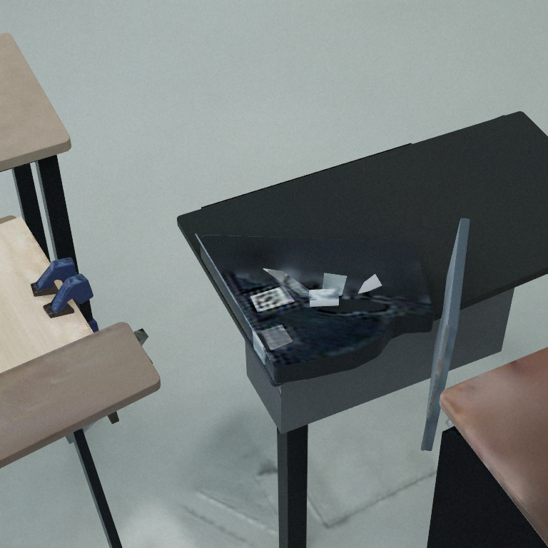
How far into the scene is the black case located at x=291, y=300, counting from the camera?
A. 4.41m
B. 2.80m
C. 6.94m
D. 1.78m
D
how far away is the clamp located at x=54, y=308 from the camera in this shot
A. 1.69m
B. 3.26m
A
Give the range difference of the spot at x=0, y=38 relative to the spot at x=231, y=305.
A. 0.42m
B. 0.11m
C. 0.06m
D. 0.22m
A
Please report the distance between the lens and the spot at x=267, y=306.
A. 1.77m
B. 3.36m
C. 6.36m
A
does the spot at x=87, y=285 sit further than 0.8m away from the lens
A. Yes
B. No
A
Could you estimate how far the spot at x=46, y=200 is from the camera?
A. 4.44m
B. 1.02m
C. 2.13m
C
